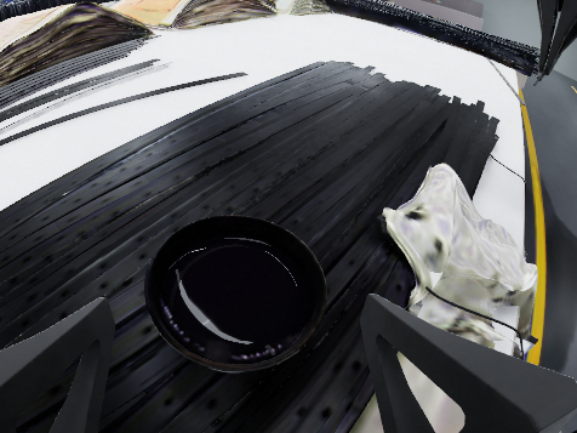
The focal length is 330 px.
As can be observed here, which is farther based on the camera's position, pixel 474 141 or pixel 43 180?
pixel 474 141

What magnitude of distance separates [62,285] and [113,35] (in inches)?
23.32

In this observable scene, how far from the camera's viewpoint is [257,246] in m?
0.136

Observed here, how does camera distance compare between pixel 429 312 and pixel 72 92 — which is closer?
pixel 429 312

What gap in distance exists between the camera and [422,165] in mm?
261

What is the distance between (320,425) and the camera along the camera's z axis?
0.352 ft

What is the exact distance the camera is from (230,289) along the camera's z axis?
0.391 ft

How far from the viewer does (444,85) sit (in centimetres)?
48.9

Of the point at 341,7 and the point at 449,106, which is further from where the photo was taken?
the point at 341,7

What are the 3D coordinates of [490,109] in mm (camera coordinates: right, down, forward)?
(317, -157, 435)

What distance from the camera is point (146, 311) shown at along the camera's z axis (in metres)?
0.144

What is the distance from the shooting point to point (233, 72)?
1.394ft

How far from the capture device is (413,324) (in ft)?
0.276

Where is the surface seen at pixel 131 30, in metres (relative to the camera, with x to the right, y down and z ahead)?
(-0.313, -0.383, 0.555)

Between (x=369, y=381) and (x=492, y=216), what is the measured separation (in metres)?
0.183

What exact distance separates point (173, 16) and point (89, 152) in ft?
1.966

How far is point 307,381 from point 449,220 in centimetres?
10.6

